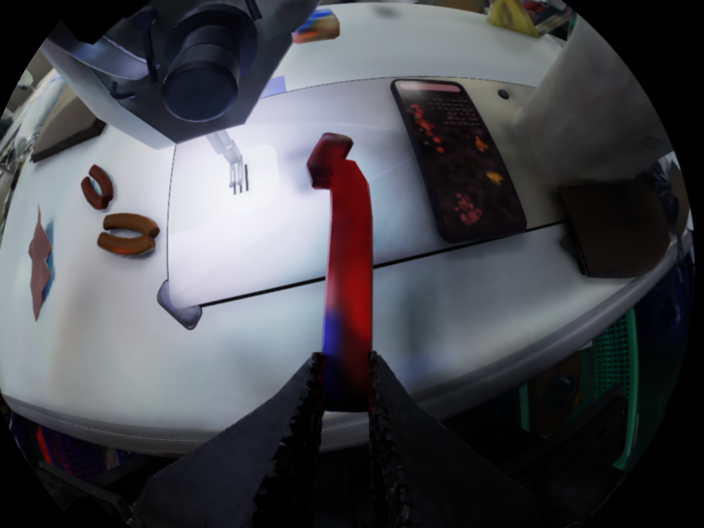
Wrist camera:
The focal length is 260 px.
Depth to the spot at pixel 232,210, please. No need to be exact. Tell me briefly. Roughly 7 inches.
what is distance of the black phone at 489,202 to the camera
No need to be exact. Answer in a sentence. It's about 7 inches away.
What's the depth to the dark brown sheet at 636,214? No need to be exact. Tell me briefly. 7 inches or so.
